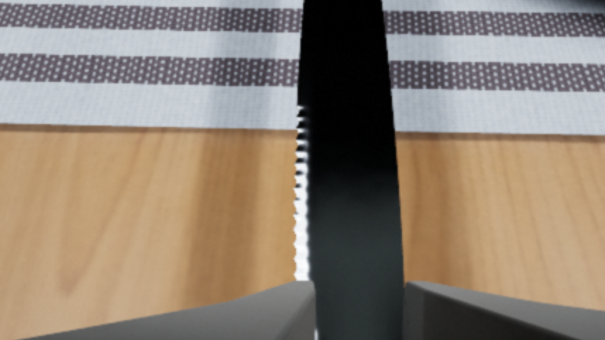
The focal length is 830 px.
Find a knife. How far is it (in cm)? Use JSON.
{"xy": [367, 281], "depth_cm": 11.0}
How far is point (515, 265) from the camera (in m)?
0.188
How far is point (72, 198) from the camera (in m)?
0.201
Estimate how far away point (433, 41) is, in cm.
23.8
